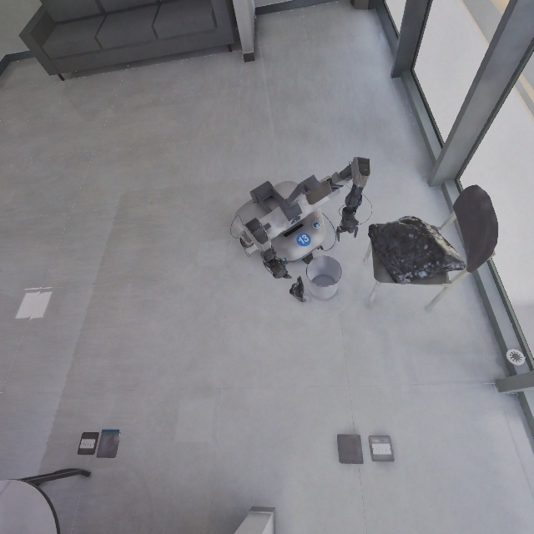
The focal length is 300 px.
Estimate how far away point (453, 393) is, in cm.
167.4
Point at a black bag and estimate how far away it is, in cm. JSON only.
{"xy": [393, 240], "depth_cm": 163.9}
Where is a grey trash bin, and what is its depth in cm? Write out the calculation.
Location: (324, 273)
Opposite edges: (324, 255), (324, 298)
Apparent size = 298 - 255 = 43 px
Physical size: about 29.9 cm
Distance = focal length * physical size / apparent size = 300 * 29.9 / 43 = 208.6 cm
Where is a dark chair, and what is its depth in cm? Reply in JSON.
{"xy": [485, 223], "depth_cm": 127.6}
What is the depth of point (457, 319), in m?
1.856
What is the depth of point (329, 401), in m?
1.748
